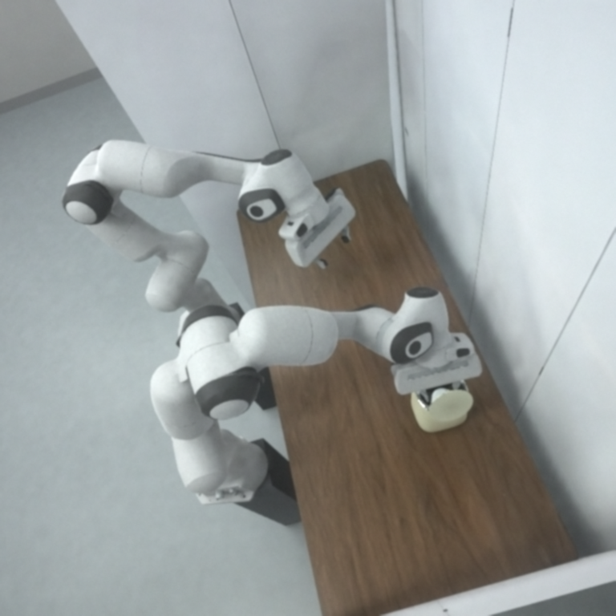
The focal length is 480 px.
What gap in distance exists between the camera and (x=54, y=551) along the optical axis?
2.093 metres

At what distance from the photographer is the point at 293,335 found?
2.730 ft

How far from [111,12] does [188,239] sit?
58.8 cm

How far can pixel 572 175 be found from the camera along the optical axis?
0.757m

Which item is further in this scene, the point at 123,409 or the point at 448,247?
the point at 123,409

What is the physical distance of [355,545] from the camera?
1172mm

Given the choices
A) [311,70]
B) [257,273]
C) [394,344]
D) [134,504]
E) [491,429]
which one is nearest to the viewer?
[394,344]

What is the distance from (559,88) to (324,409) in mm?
943

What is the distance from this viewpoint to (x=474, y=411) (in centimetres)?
126.8

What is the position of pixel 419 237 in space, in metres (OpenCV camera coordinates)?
(0.366, -0.232, 1.580)

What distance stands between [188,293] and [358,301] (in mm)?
515

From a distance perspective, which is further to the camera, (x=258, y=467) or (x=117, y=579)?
(x=117, y=579)

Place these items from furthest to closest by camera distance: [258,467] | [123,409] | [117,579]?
[123,409] > [117,579] > [258,467]

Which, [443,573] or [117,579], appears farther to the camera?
[117,579]

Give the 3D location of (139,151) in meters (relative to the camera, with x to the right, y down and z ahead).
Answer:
(-0.366, -0.340, 1.052)

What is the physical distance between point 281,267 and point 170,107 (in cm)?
59.6

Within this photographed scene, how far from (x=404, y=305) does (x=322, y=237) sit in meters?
0.274

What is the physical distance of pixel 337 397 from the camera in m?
1.369

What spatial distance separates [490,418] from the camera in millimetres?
1250

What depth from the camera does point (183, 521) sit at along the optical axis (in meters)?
2.036

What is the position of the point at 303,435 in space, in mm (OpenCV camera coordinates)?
(-12, 352, 1336)

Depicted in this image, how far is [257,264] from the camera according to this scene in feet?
5.484

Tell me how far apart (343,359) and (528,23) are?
926mm
